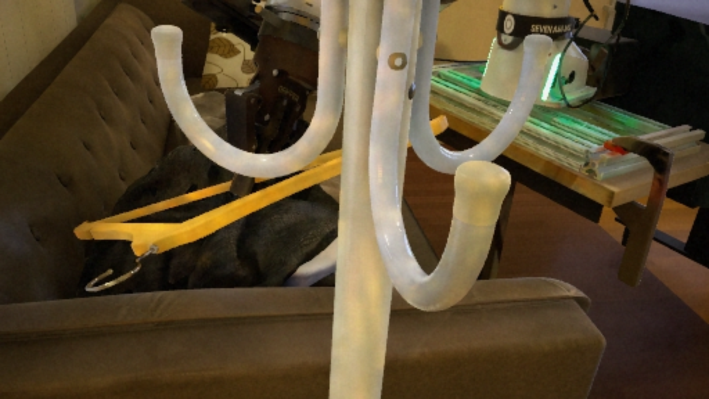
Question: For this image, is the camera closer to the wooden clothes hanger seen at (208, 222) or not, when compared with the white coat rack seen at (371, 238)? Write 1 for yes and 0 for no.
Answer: 0

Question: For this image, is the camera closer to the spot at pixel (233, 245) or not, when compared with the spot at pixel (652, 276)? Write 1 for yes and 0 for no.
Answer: 1

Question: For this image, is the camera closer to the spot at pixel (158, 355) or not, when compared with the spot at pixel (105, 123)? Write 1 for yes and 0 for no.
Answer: 1

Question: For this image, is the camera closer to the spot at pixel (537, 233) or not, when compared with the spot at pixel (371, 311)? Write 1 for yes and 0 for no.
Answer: 0

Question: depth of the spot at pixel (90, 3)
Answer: It's 77.7 in away.

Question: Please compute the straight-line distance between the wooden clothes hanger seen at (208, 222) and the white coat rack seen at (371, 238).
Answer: They're about 7.0 in apart.

